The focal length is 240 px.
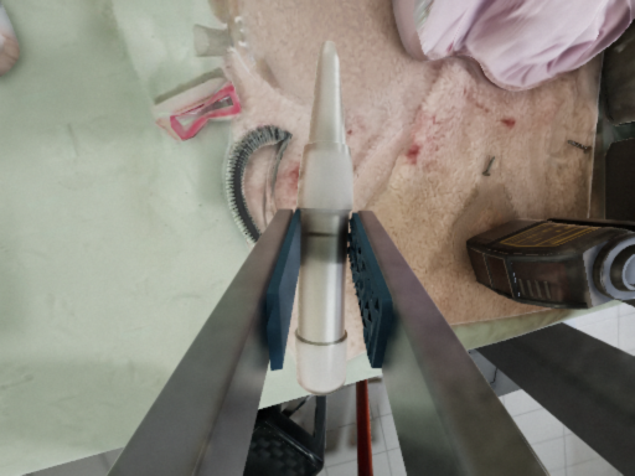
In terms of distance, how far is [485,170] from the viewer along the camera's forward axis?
263mm

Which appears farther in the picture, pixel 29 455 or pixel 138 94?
pixel 29 455

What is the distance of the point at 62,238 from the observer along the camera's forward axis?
0.242 m

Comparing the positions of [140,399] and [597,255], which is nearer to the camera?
[597,255]

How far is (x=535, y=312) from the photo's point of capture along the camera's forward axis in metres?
0.302

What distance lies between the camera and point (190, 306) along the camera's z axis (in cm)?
26.4

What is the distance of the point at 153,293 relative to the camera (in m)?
0.258

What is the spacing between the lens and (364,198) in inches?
10.24

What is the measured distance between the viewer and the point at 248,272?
0.052 meters

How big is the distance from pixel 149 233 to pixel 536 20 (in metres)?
0.382

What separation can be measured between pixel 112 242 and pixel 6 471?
12.06 inches

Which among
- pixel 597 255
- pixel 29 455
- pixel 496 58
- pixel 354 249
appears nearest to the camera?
pixel 354 249

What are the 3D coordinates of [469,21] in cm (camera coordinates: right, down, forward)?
(12.9, -18.4, 20.7)

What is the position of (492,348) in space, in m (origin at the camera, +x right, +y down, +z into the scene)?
(0.460, 0.291, 0.638)

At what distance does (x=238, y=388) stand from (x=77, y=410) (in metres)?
0.393

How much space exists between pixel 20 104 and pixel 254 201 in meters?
0.224

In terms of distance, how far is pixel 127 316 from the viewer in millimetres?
260

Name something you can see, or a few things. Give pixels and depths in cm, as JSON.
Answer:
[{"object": "grey coiled cord", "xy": [243, 148], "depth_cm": 22.5}, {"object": "pink plastic clip", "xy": [222, 94], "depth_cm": 22.7}, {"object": "reddish-brown rod", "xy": [361, 419], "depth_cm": 79.8}, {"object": "silver handpiece", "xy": [324, 222], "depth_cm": 8.6}]
